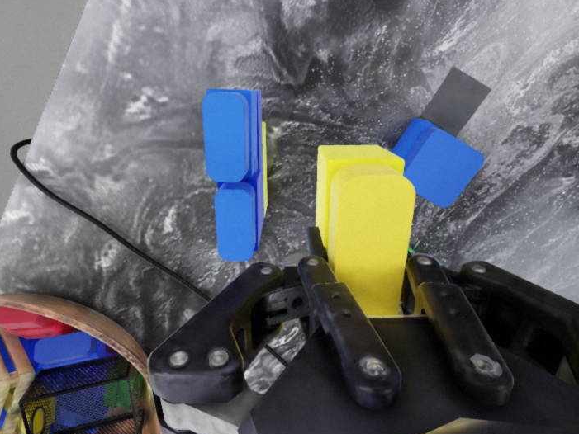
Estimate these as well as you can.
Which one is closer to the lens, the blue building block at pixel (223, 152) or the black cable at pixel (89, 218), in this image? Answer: the blue building block
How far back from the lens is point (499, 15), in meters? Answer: 0.308 m
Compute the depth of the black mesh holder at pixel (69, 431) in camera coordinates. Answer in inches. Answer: 16.7 in
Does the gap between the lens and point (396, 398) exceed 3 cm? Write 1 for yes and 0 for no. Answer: 1
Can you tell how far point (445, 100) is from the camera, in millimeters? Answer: 336 mm
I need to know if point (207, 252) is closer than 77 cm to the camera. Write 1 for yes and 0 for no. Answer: 1
